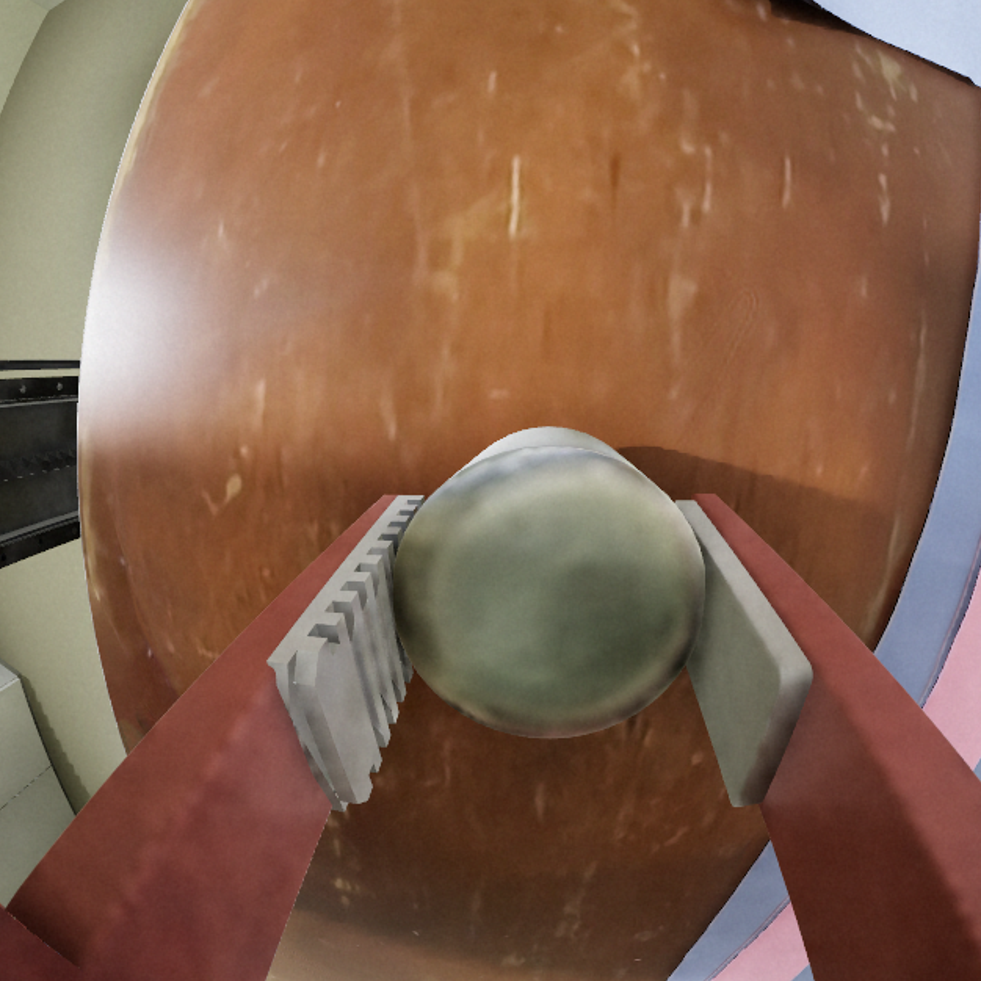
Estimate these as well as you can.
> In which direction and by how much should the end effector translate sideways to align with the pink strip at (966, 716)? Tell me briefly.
My estimate is 14.5 centimetres right.
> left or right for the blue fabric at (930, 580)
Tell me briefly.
That's right.
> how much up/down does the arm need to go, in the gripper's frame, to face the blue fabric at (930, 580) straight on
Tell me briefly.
About 2.4 centimetres down.
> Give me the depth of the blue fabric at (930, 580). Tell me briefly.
10.6 centimetres or so.
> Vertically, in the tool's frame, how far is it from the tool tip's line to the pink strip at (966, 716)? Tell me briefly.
I'd say 7.5 centimetres down.
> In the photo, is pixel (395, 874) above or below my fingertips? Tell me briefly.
Pixel (395, 874) appears below the fingertips in the photo.
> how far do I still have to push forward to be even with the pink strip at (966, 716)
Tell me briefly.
1.9 centimetres ahead.
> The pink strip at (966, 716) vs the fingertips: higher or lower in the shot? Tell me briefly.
In the shot, the pink strip at (966, 716) appears lower than the fingertips.
